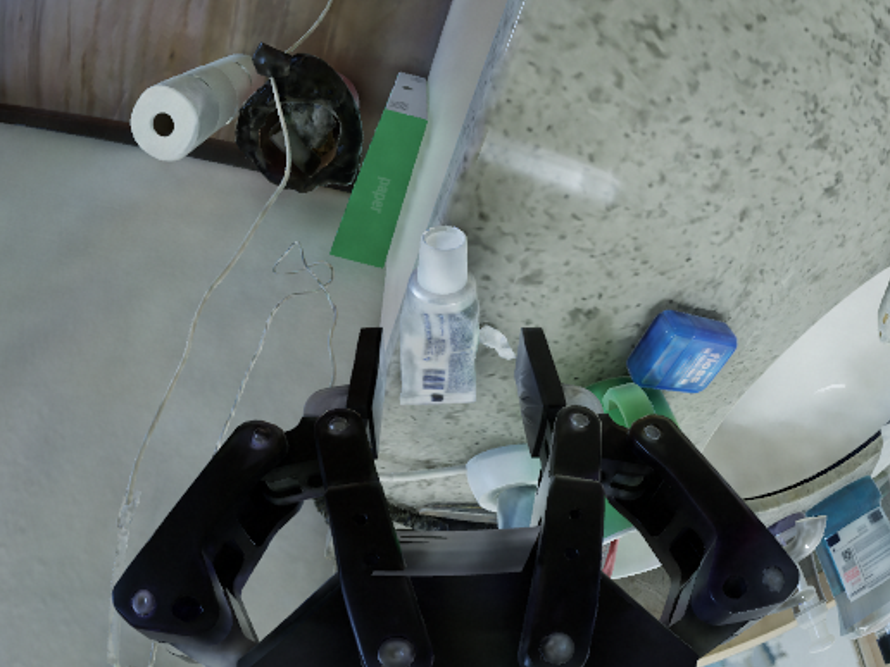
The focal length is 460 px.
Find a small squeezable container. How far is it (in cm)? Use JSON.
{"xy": [426, 335], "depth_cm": 18.3}
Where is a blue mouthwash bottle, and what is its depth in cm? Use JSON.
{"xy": [870, 536], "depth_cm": 31.0}
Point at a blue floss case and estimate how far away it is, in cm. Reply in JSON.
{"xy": [706, 349], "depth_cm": 18.8}
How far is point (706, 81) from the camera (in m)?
0.135
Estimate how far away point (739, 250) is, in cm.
17.7
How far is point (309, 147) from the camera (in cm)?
79.0
